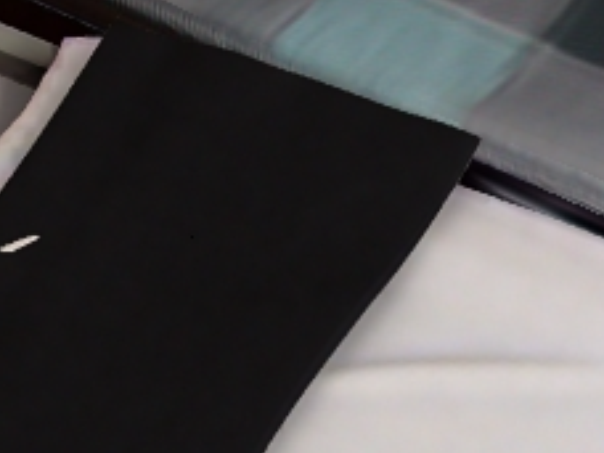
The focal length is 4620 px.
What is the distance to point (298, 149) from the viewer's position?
2.070 metres

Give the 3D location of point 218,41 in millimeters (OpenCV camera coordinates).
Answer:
(-42, -93, 2320)

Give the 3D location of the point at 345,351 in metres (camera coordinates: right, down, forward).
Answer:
(0.019, 0.054, 2.011)

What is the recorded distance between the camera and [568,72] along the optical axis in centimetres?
228.6

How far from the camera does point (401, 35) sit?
230.6 cm

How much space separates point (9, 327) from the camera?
2018mm

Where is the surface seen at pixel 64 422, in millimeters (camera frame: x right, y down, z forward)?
(-102, 84, 1976)

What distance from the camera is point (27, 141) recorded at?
2.104 meters

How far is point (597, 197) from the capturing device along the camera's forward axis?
2.240m

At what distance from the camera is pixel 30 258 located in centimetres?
204.8

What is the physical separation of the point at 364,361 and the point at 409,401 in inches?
1.19

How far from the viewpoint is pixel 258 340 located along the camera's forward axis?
6.574 feet

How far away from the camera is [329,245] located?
2038mm

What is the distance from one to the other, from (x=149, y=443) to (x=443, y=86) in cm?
37.8
